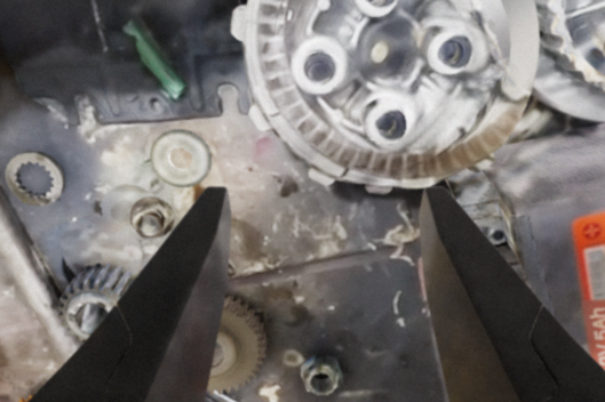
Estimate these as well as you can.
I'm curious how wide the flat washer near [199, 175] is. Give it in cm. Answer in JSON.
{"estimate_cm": 2.9}
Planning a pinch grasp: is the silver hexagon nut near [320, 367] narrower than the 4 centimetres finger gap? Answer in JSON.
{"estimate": true}
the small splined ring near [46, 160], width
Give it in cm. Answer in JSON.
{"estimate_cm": 2.8}
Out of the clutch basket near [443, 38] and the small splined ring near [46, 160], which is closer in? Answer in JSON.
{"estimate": "clutch basket"}
